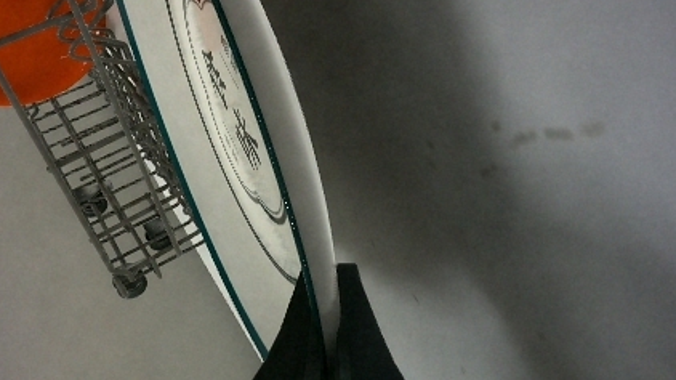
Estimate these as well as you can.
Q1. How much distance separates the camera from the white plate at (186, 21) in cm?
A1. 20.3 cm.

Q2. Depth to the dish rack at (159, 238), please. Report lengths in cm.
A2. 59.6 cm.

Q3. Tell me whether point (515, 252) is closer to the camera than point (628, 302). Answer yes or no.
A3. No.

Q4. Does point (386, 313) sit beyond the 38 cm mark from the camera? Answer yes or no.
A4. No.

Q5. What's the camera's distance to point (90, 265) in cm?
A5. 75.5 cm.

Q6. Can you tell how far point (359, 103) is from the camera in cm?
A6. 17.6 cm.

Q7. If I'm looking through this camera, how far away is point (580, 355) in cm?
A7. 13.8 cm.

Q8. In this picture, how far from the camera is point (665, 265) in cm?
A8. 10.4 cm.

